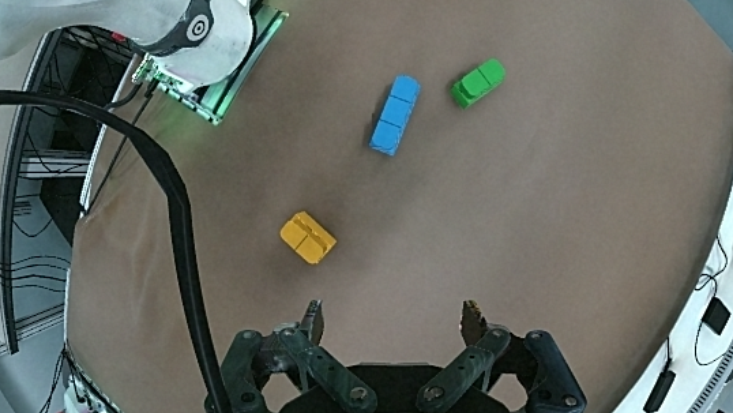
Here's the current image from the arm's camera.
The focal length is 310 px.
Report the depth value at the blue block at 387,132.
A) 76 cm B) 36 cm

B

With the gripper opened to 3 cm, will the yellow block at 304,229 fit between the fingers?
A) No B) Yes

A

How far apart are the green block at 472,92 and the blue block at 387,132 in real space, point to point?
A) 26 cm B) 11 cm C) 38 cm D) 17 cm

B

Please tell me the depth of the yellow block at 304,229 as seen from the camera.
A) 59 cm B) 37 cm

B

